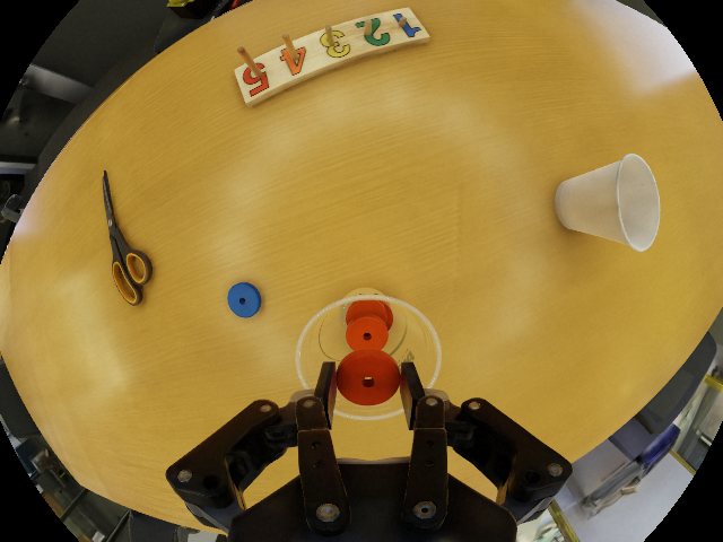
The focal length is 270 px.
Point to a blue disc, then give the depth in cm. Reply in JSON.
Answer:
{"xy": [236, 300], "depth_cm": 26.1}

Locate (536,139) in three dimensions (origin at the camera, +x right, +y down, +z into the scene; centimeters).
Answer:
(20.0, -15.1, 23.8)

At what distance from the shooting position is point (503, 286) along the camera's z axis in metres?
0.27

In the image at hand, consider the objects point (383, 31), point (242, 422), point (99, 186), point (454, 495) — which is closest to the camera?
point (454, 495)

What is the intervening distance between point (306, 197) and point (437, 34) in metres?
0.25

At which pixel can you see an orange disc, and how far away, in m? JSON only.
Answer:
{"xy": [353, 392], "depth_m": 0.148}

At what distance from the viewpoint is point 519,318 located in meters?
0.27

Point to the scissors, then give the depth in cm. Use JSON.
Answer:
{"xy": [121, 252], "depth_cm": 25.0}

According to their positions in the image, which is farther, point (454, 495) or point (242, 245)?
point (242, 245)

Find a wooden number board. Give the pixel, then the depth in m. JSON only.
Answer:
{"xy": [332, 40], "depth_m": 0.201}

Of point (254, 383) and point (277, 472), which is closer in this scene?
point (254, 383)

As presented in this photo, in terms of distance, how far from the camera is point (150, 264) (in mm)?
259

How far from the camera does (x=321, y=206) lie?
0.832 ft

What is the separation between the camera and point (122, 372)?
0.963 ft

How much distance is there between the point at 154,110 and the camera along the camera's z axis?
0.750 ft

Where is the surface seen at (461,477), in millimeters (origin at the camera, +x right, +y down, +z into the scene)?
(160, 330, 322)

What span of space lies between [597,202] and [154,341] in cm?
53.3

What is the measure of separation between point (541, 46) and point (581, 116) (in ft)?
0.36

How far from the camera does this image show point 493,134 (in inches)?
9.41

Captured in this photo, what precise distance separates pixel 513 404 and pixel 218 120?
509 millimetres

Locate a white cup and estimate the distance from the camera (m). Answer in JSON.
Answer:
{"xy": [627, 210], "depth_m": 0.187}

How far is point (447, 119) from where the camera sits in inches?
9.34
